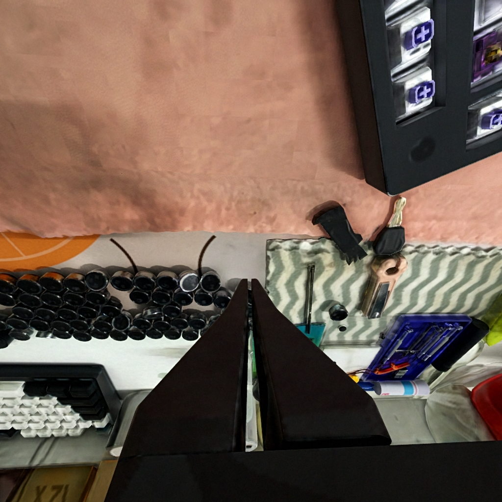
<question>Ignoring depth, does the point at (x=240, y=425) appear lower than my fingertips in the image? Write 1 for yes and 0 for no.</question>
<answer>1.</answer>
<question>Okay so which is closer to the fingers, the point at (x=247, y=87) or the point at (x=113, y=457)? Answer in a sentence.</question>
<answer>Between the point at (x=247, y=87) and the point at (x=113, y=457), the closer to the fingers is the point at (x=247, y=87).</answer>
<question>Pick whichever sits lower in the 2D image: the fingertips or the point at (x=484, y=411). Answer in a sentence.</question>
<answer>The point at (x=484, y=411) is lower in the 2D image.</answer>
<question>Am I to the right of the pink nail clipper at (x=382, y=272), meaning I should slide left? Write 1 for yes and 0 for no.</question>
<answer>0</answer>
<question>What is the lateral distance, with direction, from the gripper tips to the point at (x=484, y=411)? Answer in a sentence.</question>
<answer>Relative to the jaws, the side-to-side position of the point at (x=484, y=411) is 30.8 centimetres right.</answer>
